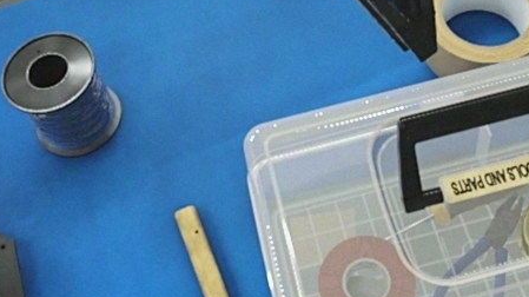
The span of the blue wire spool along its longest direction is 11.5 centimetres.
The width across the blue wire spool works out to 7.3 centimetres.
